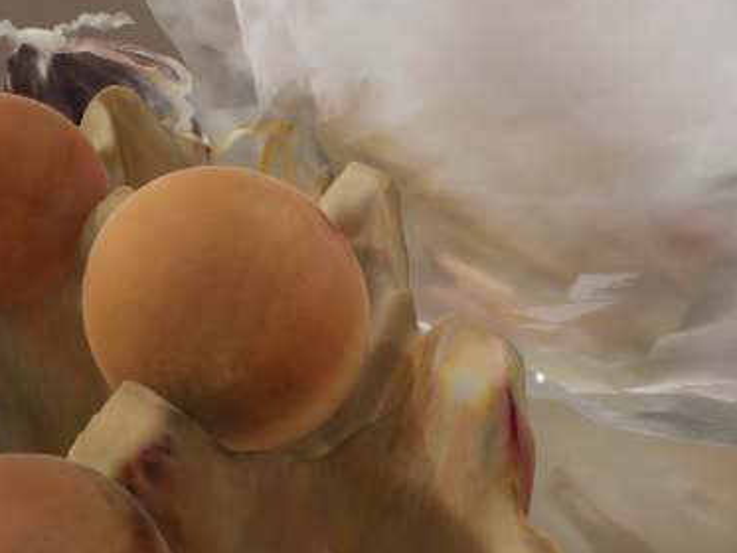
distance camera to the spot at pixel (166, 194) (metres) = 0.08
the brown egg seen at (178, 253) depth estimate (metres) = 0.07
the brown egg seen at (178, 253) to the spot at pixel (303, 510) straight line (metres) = 0.05
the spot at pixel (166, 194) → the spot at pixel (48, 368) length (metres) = 0.06
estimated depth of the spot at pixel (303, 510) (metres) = 0.09
